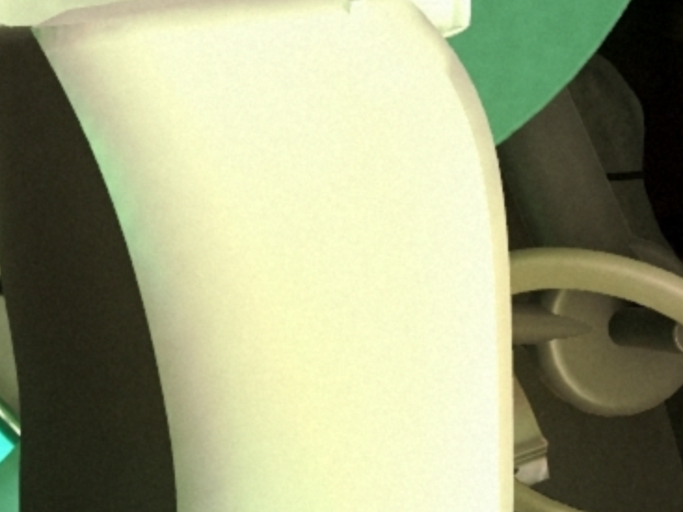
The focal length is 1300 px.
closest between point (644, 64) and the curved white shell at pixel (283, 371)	the curved white shell at pixel (283, 371)
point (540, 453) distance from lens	0.431 m
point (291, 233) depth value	0.127 m
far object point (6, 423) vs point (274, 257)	point (6, 423)
